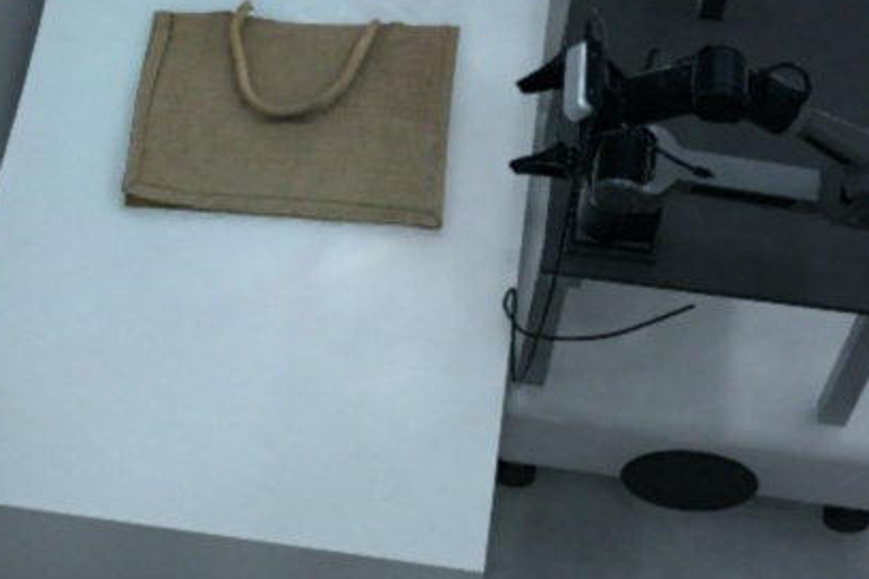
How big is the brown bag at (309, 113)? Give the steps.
True size ~ 39.0 cm
Edges: (136, 99), (449, 126)
Apparent size = sqrt((449 - 136)**2 + (126 - 99)**2) = 314 px
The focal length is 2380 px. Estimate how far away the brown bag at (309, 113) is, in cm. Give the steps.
Depth = focal length * true size / apparent size = 2380 * 39.0 / 314 = 295.6 cm
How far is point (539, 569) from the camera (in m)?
3.49
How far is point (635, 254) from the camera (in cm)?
277.1
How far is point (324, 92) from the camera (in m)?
2.98
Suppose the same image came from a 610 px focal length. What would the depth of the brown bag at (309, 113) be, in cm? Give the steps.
Depth = focal length * true size / apparent size = 610 * 39.0 / 314 = 75.8 cm
